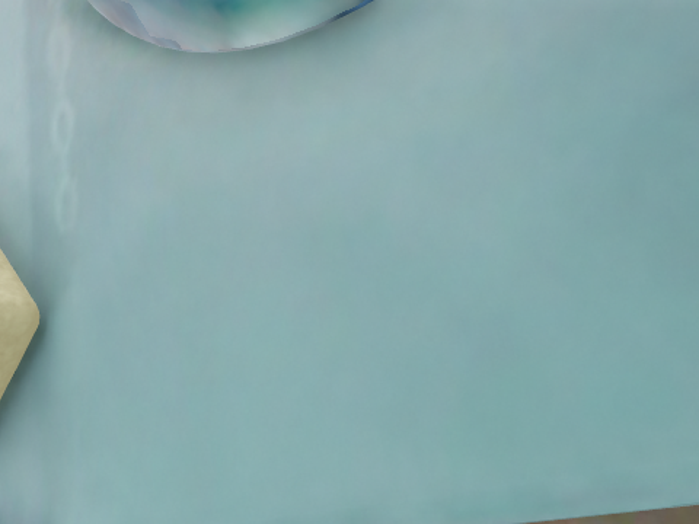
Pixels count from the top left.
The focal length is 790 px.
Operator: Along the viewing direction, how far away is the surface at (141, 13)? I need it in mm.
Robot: About 223 millimetres.
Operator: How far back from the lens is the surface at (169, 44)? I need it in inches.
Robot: About 8.9 inches.
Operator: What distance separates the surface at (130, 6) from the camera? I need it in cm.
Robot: About 22.4 centimetres.
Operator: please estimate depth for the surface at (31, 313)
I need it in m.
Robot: About 0.250 metres.
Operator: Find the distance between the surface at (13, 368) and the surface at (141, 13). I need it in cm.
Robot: About 11.9 centimetres.
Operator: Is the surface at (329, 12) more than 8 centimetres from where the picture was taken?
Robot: Yes.
